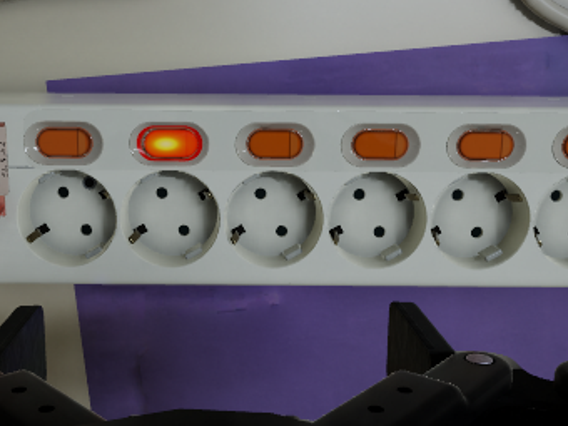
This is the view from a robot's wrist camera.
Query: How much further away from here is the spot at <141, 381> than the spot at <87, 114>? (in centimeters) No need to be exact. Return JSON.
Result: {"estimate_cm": 7}
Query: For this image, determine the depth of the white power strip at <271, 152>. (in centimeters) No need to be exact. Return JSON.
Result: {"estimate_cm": 30}
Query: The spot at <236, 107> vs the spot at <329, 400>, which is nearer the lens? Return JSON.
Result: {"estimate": "spot at <236, 107>"}
